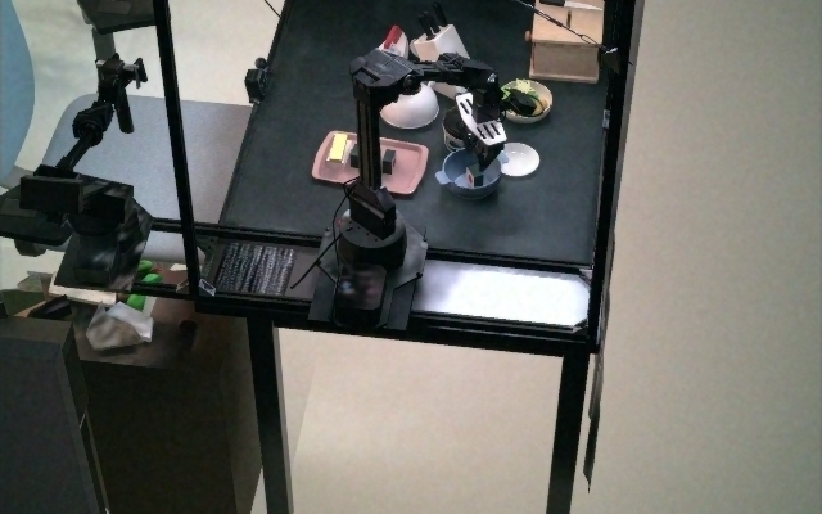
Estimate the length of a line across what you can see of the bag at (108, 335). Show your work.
True span ≈ 7.6 cm
Edges: (97, 350), (121, 321)
Span in pixels = √((121 − 97)² + (350 − 321)²) = 38 px
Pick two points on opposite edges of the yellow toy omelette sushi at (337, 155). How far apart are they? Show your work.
True span ≈ 7.8 cm
Edges: (333, 169), (345, 135)
Span in pixels = √((345 − 333)² + (169 − 135)²) = 36 px
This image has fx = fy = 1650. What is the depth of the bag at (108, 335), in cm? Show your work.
Depth = focal length × true span / span in pixels = 1650 × 7.6 / 38 = 330.0 cm
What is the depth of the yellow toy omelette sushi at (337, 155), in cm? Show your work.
Depth = focal length × true span / span in pixels = 1650 × 7.8 / 36 = 357.5 cm
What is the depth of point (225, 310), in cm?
312.0
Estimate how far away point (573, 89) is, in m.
3.541
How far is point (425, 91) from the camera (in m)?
3.434
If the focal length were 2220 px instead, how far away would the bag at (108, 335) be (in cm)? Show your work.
Depth = focal length × true span / span in pixels = 2220 × 7.6 / 38 = 444.0 cm
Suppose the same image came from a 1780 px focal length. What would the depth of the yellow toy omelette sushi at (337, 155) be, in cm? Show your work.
Depth = focal length × true span / span in pixels = 1780 × 7.8 / 36 = 385.7 cm
